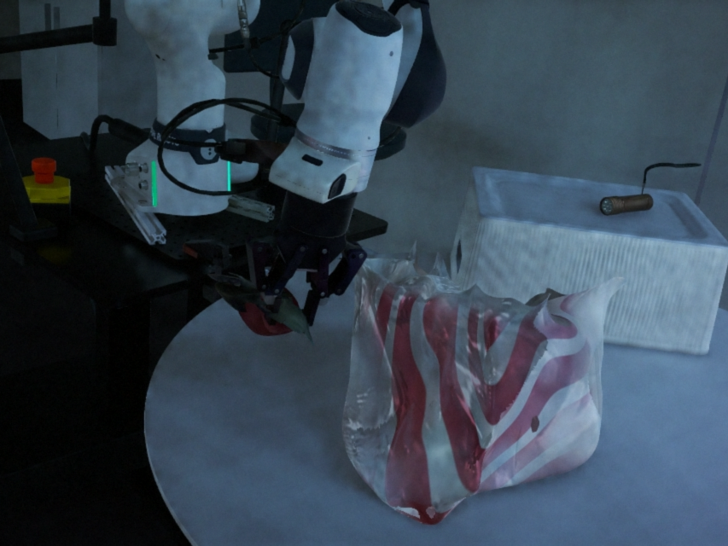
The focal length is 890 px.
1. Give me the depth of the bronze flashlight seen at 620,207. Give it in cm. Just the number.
132
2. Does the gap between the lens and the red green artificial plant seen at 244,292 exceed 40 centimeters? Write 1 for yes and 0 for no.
1
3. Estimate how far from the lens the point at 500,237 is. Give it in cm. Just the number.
125
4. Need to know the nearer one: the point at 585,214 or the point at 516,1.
point at 585,214
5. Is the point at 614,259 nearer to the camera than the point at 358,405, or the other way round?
point at 358,405
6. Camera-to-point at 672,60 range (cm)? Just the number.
223
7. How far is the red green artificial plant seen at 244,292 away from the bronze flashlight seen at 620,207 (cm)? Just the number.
61
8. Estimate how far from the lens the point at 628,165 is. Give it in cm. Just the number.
238
